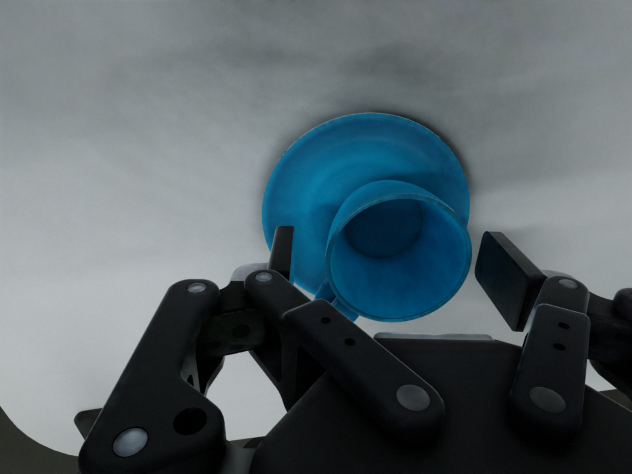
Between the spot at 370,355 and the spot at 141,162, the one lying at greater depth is the spot at 141,162.
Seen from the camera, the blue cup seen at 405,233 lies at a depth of 20 cm.
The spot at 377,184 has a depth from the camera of 17 cm.
